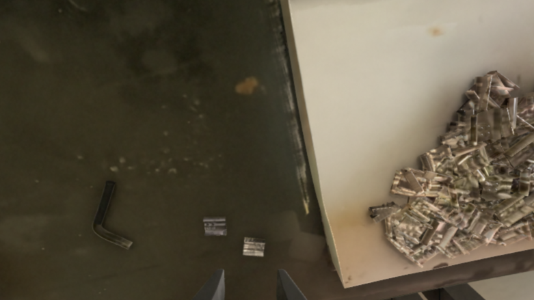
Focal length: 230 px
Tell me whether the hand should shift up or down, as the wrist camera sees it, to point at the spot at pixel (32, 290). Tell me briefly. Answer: In the picture, down.
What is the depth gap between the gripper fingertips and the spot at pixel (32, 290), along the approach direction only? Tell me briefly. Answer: Around 63 mm to go.
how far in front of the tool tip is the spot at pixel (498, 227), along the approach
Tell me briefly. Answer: 33 mm more.
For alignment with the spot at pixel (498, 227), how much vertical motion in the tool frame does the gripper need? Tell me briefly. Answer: Jog 5 mm up.
